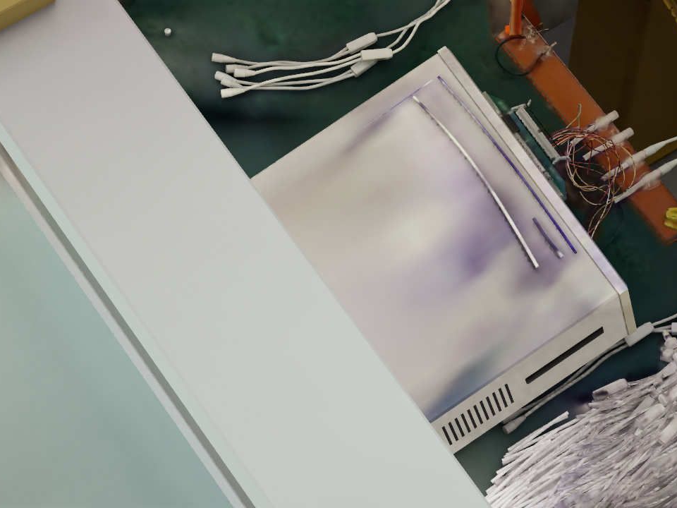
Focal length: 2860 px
direct distance the white splitter cable at [356, 70]–the spot at [572, 372] = 59 cm
direct distance the orange fixture board at [542, 68]–the spot at [42, 80] = 89 cm
direct distance the spot at [82, 206]–the spot at [337, 125] = 50 cm
direct distance the spot at [457, 179]–the spot at [629, 256] = 34 cm
camera range to the orange fixture board at [542, 68] = 416 cm
farther item, the white splitter cable at [356, 70] vs the spot at [111, 208] = The white splitter cable at [356, 70]
the spot at [572, 372] camera range = 387 cm
